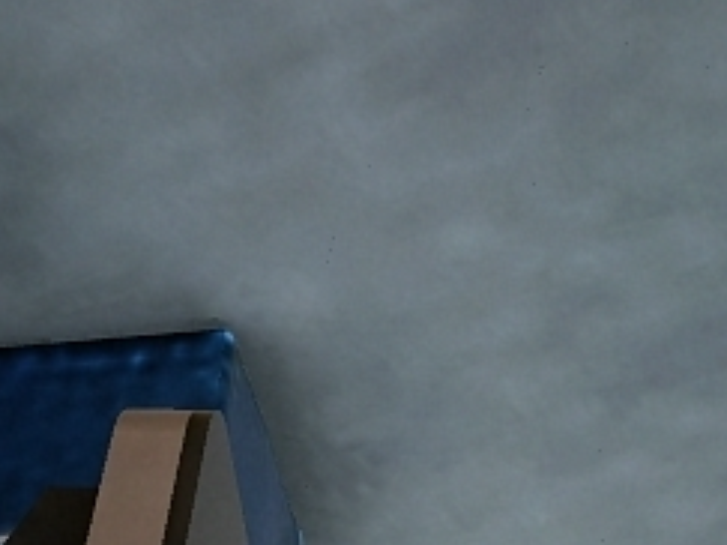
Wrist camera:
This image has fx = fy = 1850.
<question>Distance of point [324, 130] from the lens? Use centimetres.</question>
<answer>26.8 cm</answer>
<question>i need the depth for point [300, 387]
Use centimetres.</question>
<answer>30.7 cm</answer>
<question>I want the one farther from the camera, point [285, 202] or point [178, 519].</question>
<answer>point [285, 202]</answer>
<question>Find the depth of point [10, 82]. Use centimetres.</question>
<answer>26.5 cm</answer>
